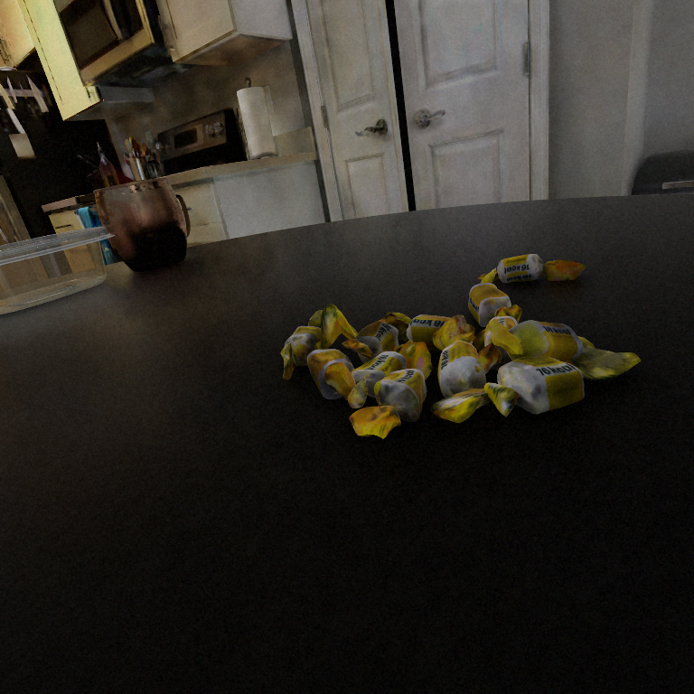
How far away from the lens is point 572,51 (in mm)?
1358

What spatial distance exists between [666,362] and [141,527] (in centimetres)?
17.2

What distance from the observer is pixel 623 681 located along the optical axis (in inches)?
2.65

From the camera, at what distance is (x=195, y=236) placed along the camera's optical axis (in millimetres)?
1887

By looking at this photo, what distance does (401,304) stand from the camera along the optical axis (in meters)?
0.25

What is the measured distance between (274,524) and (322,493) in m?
0.01

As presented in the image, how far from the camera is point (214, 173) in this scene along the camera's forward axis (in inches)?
65.86

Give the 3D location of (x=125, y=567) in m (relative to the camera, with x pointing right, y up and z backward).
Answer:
(-0.054, -0.054, -0.106)

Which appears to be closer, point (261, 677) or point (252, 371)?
point (261, 677)

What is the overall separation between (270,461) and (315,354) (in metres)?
0.05

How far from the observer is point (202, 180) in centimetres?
173.5

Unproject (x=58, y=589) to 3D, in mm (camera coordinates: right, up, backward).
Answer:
(-69, -58, -104)

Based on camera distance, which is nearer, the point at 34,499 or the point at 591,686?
the point at 591,686

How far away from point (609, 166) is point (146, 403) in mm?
1672

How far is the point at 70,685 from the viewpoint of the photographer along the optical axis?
0.08 m

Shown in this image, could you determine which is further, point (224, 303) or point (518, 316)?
point (224, 303)

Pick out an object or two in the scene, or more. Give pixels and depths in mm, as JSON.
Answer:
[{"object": "yellow wrapped candy", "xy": [546, 333], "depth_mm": 141}, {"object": "copper mug", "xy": [135, 215], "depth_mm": 499}]

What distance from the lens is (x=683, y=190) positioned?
1.42 metres
